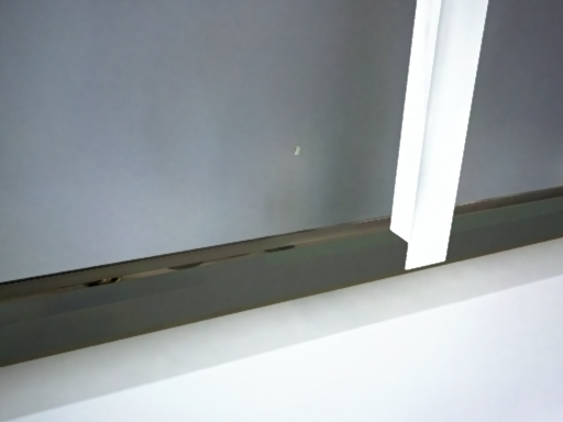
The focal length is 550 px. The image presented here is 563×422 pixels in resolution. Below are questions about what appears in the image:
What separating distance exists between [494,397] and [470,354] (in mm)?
138

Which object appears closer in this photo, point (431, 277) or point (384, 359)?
point (384, 359)

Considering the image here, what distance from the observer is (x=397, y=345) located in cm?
79.2

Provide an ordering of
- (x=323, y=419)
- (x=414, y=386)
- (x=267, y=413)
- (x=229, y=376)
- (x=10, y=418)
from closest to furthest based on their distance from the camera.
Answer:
1. (x=10, y=418)
2. (x=229, y=376)
3. (x=267, y=413)
4. (x=323, y=419)
5. (x=414, y=386)

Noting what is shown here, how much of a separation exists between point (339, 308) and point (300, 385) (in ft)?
0.393

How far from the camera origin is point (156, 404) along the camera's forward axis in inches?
25.85

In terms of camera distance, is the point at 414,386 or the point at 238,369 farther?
the point at 414,386

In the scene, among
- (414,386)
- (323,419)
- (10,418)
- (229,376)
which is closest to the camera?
(10,418)

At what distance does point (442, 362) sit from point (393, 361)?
0.328ft

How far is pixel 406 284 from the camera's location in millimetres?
851

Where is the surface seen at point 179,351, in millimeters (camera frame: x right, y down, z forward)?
(-128, 176, 694)

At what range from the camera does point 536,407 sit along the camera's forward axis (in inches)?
40.04

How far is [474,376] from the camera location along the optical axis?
899 mm

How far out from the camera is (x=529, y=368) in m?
0.957

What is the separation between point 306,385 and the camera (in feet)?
2.451

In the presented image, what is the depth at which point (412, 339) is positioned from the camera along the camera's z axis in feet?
2.624

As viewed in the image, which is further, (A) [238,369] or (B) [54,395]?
(A) [238,369]

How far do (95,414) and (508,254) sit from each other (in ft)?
2.289

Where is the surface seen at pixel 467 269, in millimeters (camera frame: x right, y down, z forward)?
(302, 95, 895)

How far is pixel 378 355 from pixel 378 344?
0.020 m

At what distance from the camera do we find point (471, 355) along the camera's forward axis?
873 mm

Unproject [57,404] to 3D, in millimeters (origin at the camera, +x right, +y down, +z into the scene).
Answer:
(-246, 213, 607)

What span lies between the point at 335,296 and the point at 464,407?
0.320 metres
